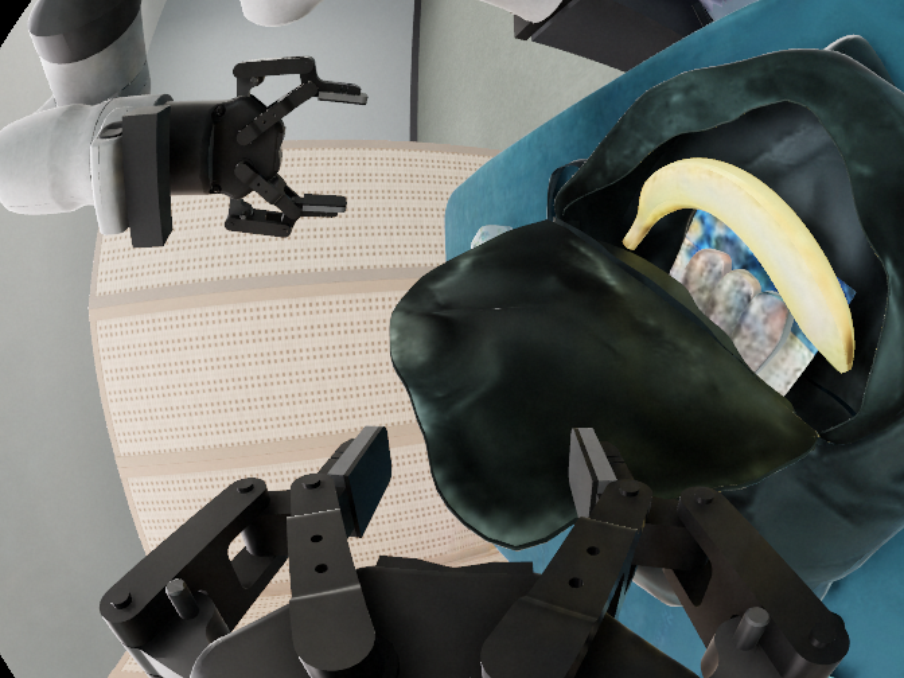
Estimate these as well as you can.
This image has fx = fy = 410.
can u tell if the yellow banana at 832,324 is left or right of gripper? right
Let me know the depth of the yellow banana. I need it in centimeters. 16.1 centimetres
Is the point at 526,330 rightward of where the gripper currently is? yes
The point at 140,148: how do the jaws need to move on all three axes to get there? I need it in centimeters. left 20.5 centimetres, up 14.8 centimetres, forward 4.6 centimetres
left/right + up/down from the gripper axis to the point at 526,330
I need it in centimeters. right 2.0 centimetres, up 2.6 centimetres
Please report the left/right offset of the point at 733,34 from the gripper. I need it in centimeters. right 18.3 centimetres
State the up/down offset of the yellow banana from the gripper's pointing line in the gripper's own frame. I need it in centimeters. up 4.2 centimetres
